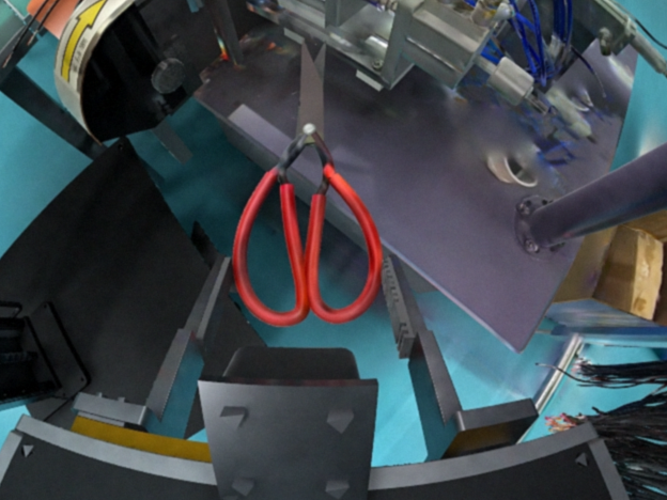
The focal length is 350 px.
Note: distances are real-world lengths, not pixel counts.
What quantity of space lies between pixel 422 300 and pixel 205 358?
54.0 cm

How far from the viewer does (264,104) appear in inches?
12.52

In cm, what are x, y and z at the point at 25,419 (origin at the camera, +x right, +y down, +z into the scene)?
(-8.4, 4.9, 6.0)

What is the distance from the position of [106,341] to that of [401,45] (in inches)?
22.60

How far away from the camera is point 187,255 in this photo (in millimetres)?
496

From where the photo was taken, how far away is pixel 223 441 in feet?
0.160

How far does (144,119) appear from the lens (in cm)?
28.2

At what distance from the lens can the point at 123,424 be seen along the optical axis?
0.071 m

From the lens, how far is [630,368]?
0.946ft

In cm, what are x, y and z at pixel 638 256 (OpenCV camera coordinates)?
(81.1, 3.4, 66.7)

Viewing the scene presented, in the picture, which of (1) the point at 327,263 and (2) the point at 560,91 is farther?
(1) the point at 327,263

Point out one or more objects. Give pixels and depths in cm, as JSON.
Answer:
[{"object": "red handled scissors", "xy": [310, 280], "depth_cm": 16.4}]

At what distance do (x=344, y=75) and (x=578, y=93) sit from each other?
1.033 ft

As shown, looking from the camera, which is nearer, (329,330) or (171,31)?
(171,31)

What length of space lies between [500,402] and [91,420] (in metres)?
0.954

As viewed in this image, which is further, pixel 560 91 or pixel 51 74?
pixel 51 74

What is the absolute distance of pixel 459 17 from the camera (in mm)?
165

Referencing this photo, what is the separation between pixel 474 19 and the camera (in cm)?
16.2
